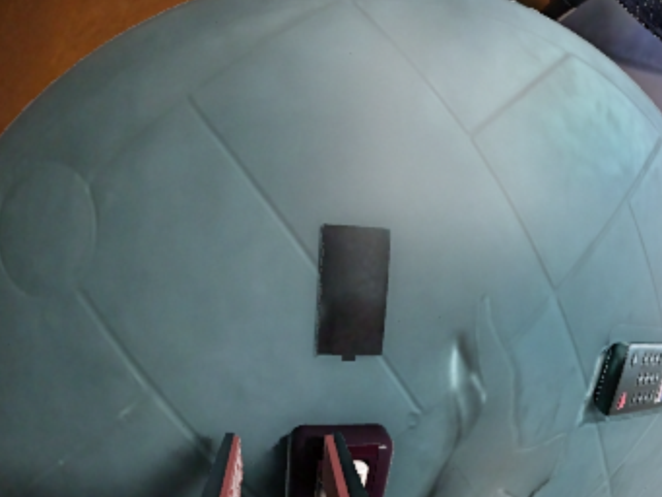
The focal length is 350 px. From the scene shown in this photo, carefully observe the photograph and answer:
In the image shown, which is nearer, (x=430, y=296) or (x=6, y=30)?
(x=430, y=296)

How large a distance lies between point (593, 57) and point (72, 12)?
1.320 metres

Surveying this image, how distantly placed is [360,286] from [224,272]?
5.7cm

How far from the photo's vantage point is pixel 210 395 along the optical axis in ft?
0.456

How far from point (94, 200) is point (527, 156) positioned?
0.695ft

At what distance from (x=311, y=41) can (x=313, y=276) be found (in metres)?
0.110

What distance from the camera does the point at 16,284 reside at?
12.5 centimetres

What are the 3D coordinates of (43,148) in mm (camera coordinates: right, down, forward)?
(-138, -55, 128)

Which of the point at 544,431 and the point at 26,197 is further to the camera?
the point at 544,431

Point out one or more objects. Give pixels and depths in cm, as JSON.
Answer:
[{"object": "remote control", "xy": [643, 383], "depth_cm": 15.4}]

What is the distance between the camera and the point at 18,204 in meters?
0.125

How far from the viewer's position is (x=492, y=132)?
0.523ft

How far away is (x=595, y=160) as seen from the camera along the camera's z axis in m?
0.171

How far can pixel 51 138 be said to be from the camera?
0.422ft

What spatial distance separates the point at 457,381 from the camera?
6.12 inches

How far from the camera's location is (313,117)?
0.482ft

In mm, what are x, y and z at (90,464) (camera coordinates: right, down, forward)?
(-124, 113, 128)

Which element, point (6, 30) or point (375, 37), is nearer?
point (375, 37)
